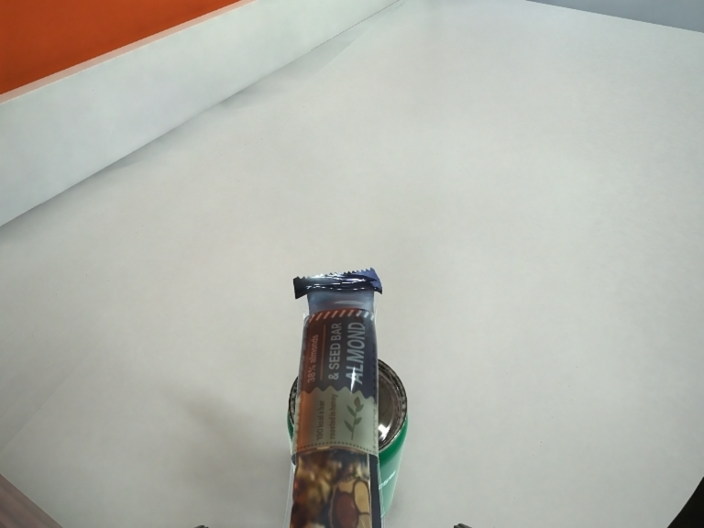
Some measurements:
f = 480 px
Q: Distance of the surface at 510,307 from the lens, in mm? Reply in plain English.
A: Measured from the camera, the surface at 510,307 is 397 mm away.
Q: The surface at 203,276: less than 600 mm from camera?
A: yes
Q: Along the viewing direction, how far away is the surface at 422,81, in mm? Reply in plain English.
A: The surface at 422,81 is at a depth of 708 mm.
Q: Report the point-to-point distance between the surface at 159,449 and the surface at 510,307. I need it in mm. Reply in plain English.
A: The vector from the surface at 159,449 to the surface at 510,307 has a length of 281 mm.
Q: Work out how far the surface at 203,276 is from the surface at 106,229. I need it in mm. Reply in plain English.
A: A straight line from the surface at 203,276 to the surface at 106,229 would be 119 mm long.
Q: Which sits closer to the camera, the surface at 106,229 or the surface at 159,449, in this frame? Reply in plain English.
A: Of the surface at 106,229 and the surface at 159,449, the one in front from the camera's view is the surface at 159,449.
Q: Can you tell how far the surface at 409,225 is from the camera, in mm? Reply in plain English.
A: The depth of the surface at 409,225 is 470 mm.
